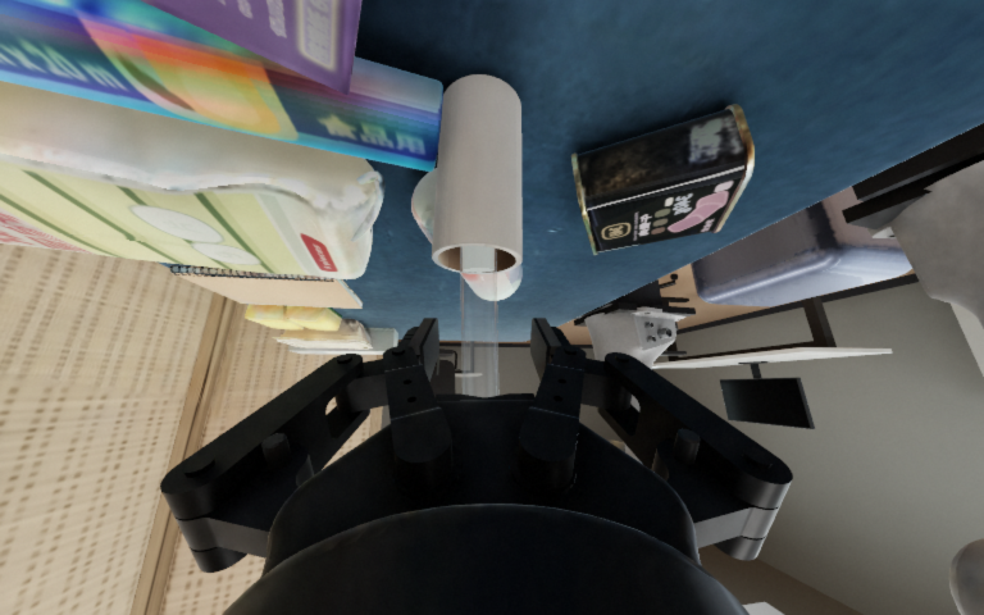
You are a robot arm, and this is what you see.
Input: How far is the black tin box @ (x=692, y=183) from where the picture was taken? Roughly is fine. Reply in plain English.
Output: The estimated depth of the black tin box @ (x=692, y=183) from the camera is 17 centimetres.
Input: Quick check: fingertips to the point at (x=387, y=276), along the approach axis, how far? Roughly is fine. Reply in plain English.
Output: The forward distance from the fingertips along the approach axis to the point at (x=387, y=276) is 28 centimetres.
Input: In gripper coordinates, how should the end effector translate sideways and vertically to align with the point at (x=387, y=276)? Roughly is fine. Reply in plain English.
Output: In gripper coordinates, pointing the fingers straight at the point at (x=387, y=276) calls for a shift of 15 centimetres left and 3 centimetres down.
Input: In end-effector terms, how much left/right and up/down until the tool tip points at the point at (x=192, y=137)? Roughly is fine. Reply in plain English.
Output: For the TCP to aim directly at the point at (x=192, y=137), the required in-plane correction is 16 centimetres left and 10 centimetres up.
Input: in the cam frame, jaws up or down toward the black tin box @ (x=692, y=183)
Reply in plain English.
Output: To point right at the black tin box @ (x=692, y=183), the image-frame shift for the gripper is up.
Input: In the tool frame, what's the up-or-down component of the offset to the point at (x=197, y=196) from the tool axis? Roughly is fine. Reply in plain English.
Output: The TCP, moving up or down in the tool frame to center on the point at (x=197, y=196), needs to go 7 centimetres up.
